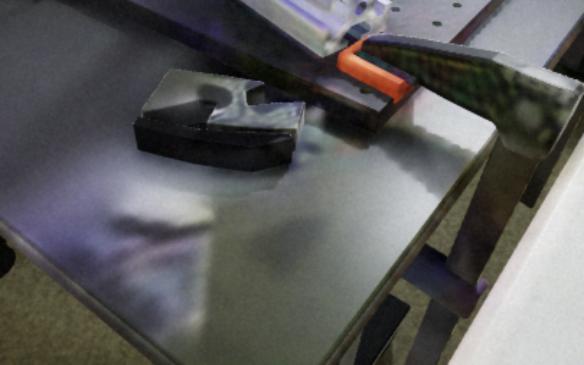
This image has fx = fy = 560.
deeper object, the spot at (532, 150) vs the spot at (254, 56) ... the spot at (254, 56)
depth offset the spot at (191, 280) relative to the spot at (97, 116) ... -0.061 meters
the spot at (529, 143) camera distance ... 0.241 meters
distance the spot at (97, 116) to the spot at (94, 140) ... 0.018 meters
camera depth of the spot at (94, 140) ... 0.251 meters
